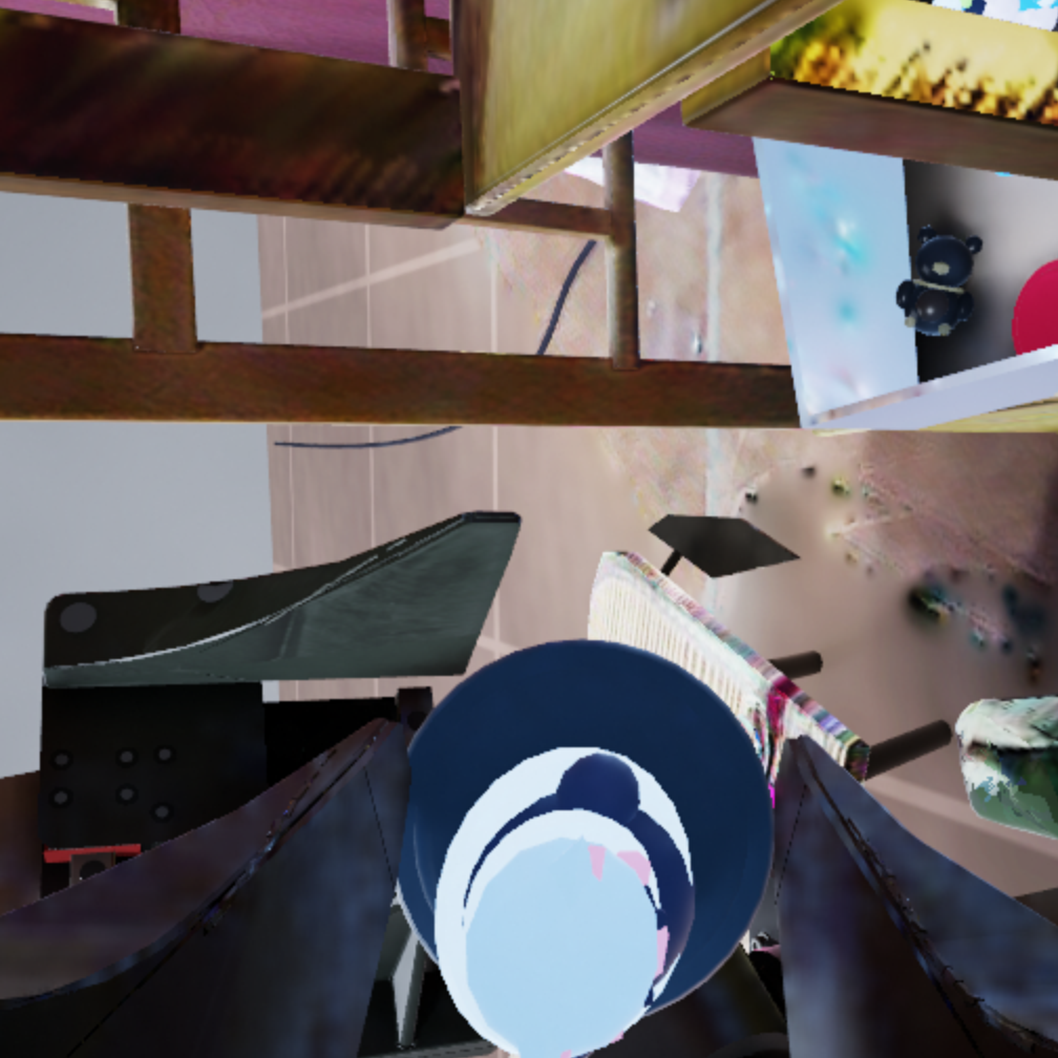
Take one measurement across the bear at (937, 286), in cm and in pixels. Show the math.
Real size ≈ 3.8 cm
Edge pixels: (927, 333), (948, 237)
Size in the image = √((948 − 927)² + (333 − 237)²) = 98 px
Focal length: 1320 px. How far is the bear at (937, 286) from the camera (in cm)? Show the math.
Distance from the camera = focal length × real size / size in the image = 1320 × 3.8 / 98 = 51.2 cm
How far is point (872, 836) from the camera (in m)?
0.109
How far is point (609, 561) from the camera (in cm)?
93.5
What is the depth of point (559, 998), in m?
0.112
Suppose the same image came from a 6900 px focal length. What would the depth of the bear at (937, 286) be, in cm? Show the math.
Distance from the camera = focal length × real size / size in the image = 6900 × 3.8 / 98 = 267.6 cm
